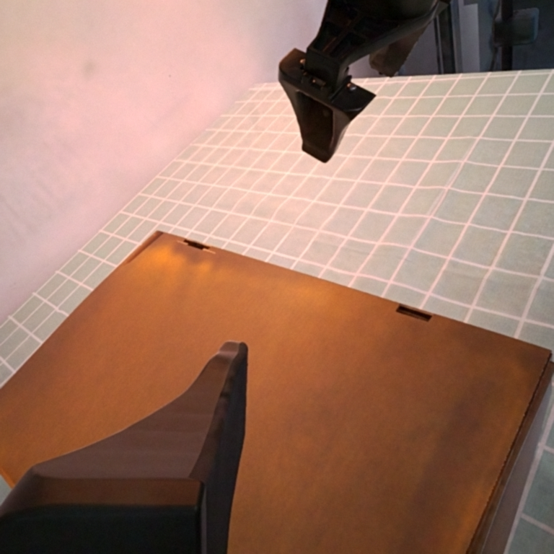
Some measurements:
Roughly how far is pixel (388, 364) from pixel (379, 199) in the actual scene?
32.2 cm.
What's the distance between pixel (400, 388) and pixel (498, 29)?
79.3 cm.
Which is the far one, pixel (311, 126) or pixel (388, 364)?
Pixel (311, 126).
Is pixel (498, 29) farther from the camera than pixel (205, 330), or is it the other way around?
Pixel (498, 29).
